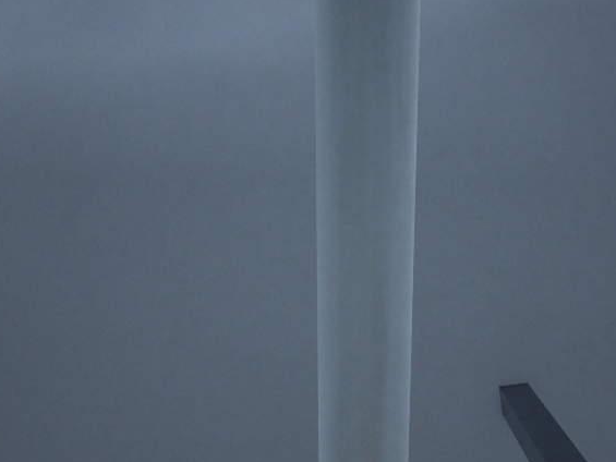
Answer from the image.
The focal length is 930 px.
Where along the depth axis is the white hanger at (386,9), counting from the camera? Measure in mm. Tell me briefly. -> The white hanger at (386,9) sits 52 mm from the camera.
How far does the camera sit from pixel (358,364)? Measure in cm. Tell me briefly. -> The estimated depth of pixel (358,364) from the camera is 5.8 cm.
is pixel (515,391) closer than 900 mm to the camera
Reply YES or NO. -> NO
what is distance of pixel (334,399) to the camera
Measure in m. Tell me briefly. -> Pixel (334,399) is at a depth of 0.060 m.
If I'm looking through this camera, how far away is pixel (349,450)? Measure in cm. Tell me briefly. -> The estimated depth of pixel (349,450) from the camera is 6.1 cm.
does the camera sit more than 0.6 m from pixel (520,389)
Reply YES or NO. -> YES
